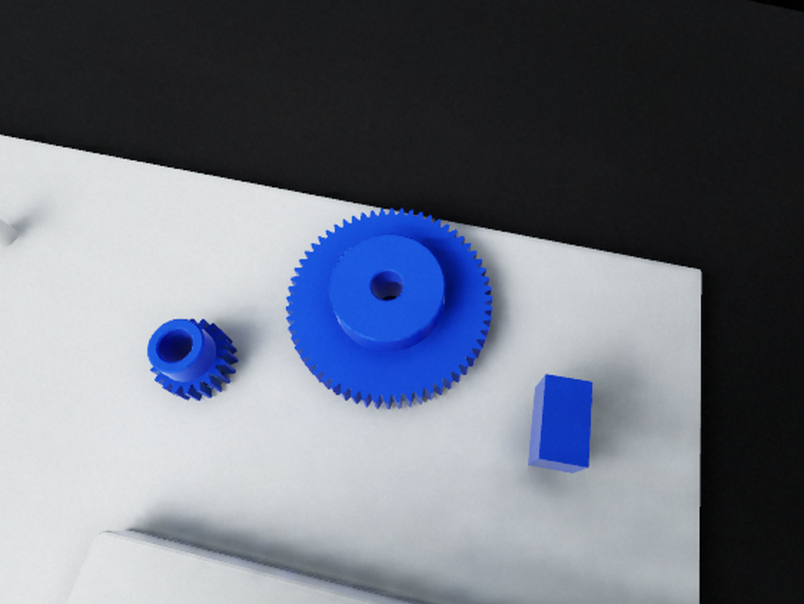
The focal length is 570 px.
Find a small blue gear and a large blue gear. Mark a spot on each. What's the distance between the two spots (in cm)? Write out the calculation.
Small blue gear: at (179, 369), depth ~ 15.3 cm
Large blue gear: at (366, 368), depth ~ 16.4 cm
Difference across the image ~ 4.9 cm
Depth difference = 16.4 - 15.3 = 1.1 cm
Distance = sqrt(difference across the image**2 + depth difference**2) = sqrt(4.9**2 + 1.1**2) = 5.0 cm
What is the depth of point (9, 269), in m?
0.189
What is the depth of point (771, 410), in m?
0.175
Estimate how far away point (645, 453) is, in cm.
16.4
